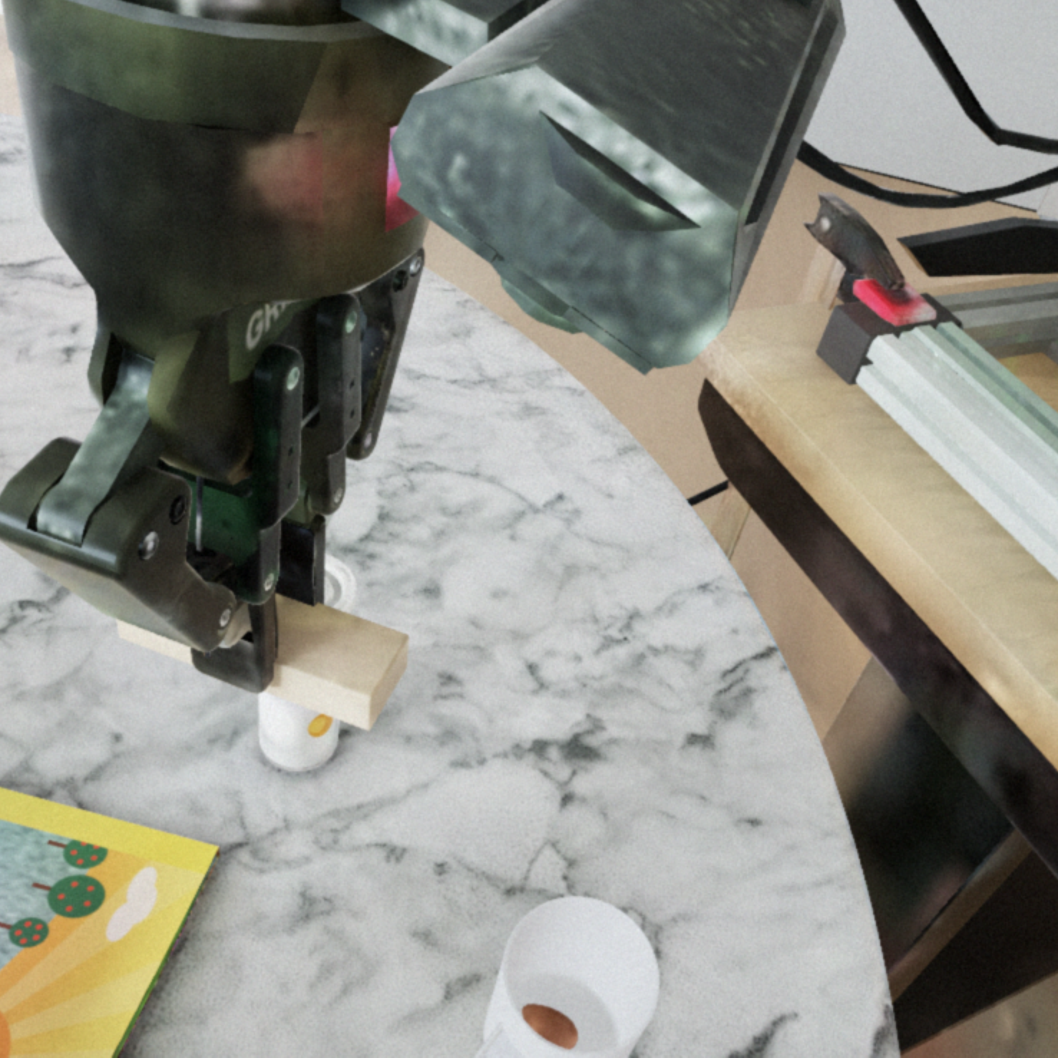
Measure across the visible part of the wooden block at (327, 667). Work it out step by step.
True size ≈ 2.7 cm
Edge pixels: (313, 709), (347, 613)
Apparent size = sqrt((347 - 313)^2 + (709 - 613)^2) = 102 px
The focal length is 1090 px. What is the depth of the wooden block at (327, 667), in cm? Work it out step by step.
Depth = focal length * true size / apparent size = 1090 * 2.7 / 102 = 28.9 cm
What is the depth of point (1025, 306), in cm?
76.7
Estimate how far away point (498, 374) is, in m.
0.608
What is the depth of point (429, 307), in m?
0.645
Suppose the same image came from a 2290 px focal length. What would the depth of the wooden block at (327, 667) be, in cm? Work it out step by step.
Depth = focal length * true size / apparent size = 2290 * 2.7 / 102 = 60.6 cm
